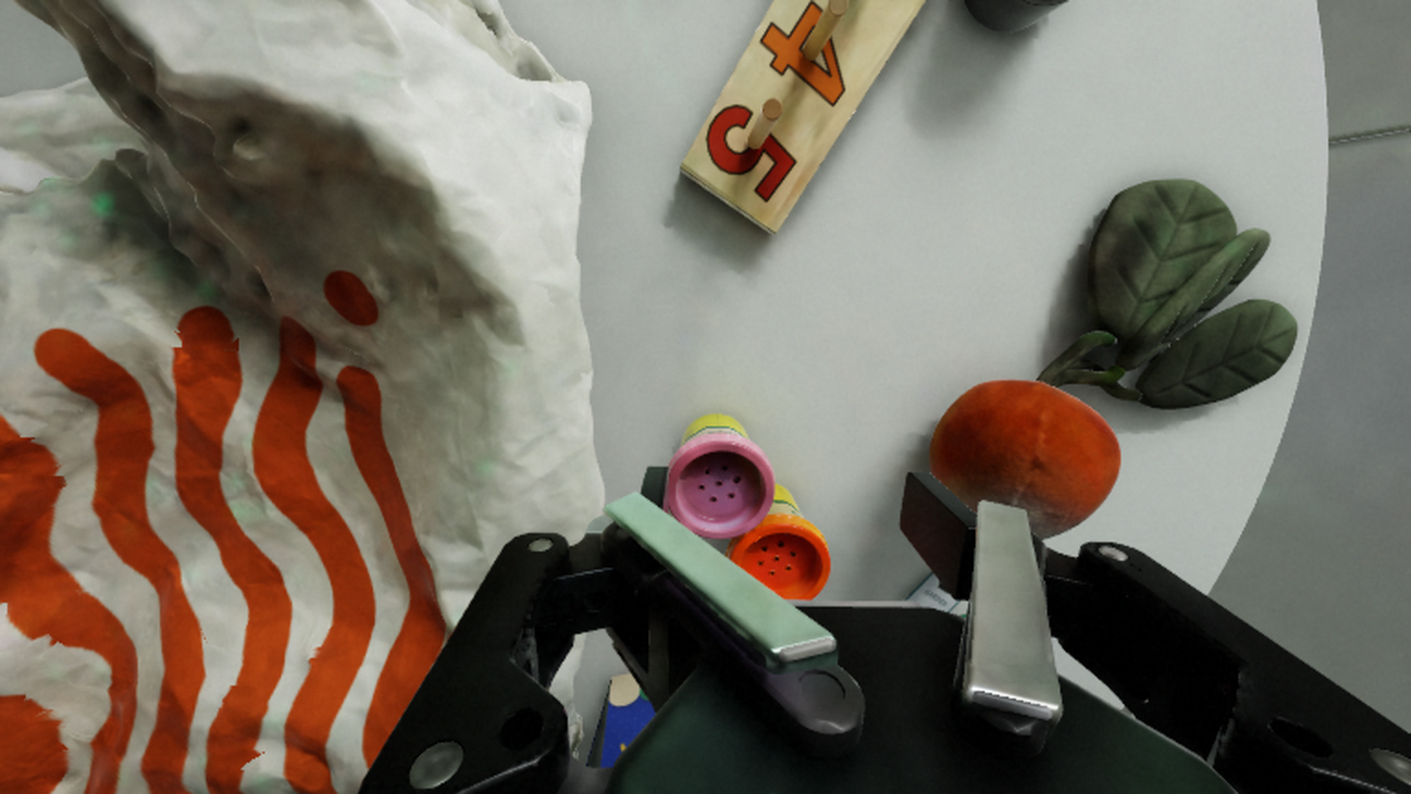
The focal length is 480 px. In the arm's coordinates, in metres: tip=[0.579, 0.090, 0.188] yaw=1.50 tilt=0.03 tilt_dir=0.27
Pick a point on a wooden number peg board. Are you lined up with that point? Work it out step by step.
Wooden number peg board: at (801, 92)
Where the gripper would land: (749, 397)
Offset right in the image: about 0.014 m
Offset up in the image: about 0.142 m
Image right, in the arm's axes = (cos(yaw), sin(yaw)) = (cos(1.50), sin(1.50)) = (0.071, 0.997)
Image up, in the arm's axes = (-sin(yaw), cos(yaw)) = (-0.997, 0.071)
Move = offset right * image right + offset up * image up = 0.014 * (0.071, 0.997) + 0.142 * (-0.997, 0.071) = (-0.141, 0.024) m
Goal = tip + move = (0.579, 0.090) + (-0.141, 0.024) = (0.438, 0.114) m
Distance to move = sqrt((-0.141)^2 + 0.024^2) = 0.143 m
Lined up (within 0.02 m)? 0.143 >= 0.02, so no
